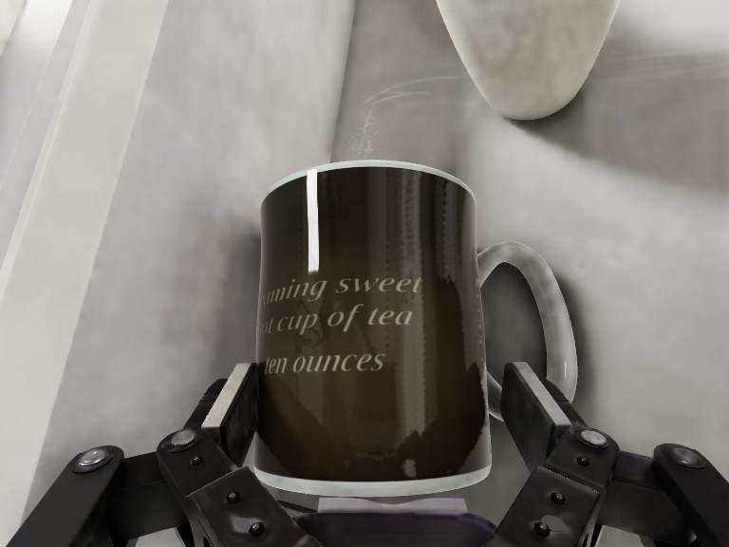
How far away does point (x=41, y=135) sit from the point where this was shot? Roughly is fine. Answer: ~12 inches
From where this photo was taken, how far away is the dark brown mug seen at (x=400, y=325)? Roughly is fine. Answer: ~5 inches
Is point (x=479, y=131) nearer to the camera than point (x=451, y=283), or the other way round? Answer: point (x=451, y=283)
